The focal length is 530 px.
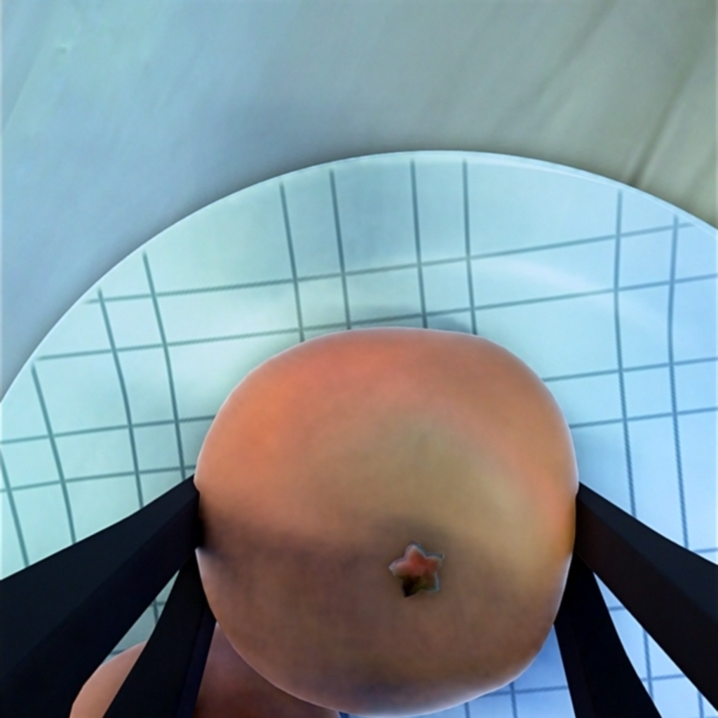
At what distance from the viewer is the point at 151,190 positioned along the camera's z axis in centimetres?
14.0

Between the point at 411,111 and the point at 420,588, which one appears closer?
the point at 420,588

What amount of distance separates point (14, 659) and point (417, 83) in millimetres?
140

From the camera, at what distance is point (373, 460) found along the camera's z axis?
7.9cm

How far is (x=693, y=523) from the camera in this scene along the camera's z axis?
0.135m

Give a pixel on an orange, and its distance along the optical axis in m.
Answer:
(383, 586), 0.077 m

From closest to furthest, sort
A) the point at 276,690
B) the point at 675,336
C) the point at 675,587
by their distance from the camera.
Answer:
the point at 675,587
the point at 276,690
the point at 675,336

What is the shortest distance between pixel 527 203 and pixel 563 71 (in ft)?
0.126

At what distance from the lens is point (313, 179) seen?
4.97 inches

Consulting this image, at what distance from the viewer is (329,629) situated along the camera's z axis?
77 mm

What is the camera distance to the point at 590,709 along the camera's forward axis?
0.284 ft

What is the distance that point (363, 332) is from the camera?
0.100 m

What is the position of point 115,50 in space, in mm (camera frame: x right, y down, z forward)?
(-64, -81, 138)

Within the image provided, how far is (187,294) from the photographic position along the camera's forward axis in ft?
0.436

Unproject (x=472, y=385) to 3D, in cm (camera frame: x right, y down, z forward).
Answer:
(1.9, 0.4, 8.8)

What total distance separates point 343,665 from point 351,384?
4.2cm

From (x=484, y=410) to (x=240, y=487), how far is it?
0.041m

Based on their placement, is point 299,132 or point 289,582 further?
point 299,132
